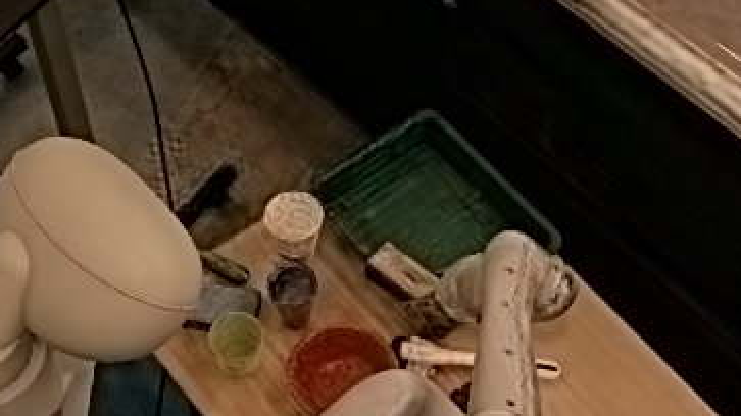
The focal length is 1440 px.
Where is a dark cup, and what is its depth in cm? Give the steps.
Location: (299, 278)
Edges: (292, 263), (292, 330)
Size in pixels = 330 - 263 = 67 px
True size ≈ 10.5 cm
Distance = focal length · true size / size in pixels = 1440 · 10.5 / 67 = 225.7 cm
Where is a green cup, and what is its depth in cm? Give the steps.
Location: (227, 343)
Edges: (235, 312), (235, 379)
Size in pixels = 379 - 312 = 67 px
True size ≈ 10.1 cm
Distance = focal length · true size / size in pixels = 1440 · 10.1 / 67 = 217.1 cm
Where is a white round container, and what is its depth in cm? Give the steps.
Location: (297, 209)
Edges: (267, 227), (320, 227)
Size in pixels = 320 - 267 = 53 px
True size ≈ 8.2 cm
Distance = focal length · true size / size in pixels = 1440 · 8.2 / 53 = 222.8 cm
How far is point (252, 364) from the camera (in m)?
2.128
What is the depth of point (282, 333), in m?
2.211
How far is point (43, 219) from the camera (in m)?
1.190
